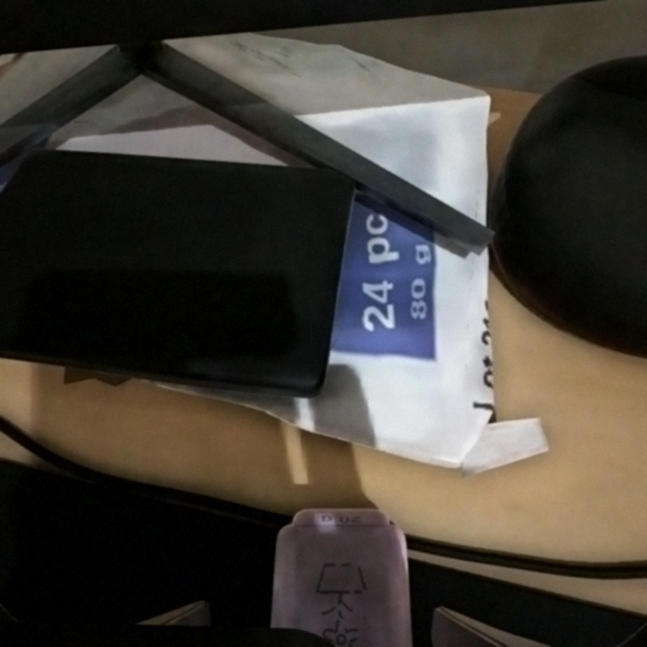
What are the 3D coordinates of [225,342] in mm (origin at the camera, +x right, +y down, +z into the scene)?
(-38, 7, 179)

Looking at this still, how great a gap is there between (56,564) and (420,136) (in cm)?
27.8

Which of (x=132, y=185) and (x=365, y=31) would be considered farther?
(x=365, y=31)

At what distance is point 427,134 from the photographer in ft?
0.908

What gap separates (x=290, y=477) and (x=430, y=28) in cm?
42.3

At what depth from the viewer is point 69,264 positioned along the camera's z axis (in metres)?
0.194

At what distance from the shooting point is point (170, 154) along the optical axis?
0.875 ft

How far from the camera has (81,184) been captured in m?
0.223

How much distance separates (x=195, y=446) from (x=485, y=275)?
15.7cm

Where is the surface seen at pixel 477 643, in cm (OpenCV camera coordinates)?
(3.4, 7.0, 10.2)

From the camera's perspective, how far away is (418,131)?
27.9 cm

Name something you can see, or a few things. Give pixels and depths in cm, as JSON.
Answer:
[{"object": "black cable", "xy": [172, 494], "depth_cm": 19.1}]

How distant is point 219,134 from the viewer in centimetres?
27.6

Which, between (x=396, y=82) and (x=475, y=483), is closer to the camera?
(x=475, y=483)

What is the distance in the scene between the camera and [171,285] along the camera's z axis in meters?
0.191

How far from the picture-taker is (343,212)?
0.704 feet

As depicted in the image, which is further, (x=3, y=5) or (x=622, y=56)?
(x=622, y=56)

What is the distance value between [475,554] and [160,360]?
14.2 centimetres
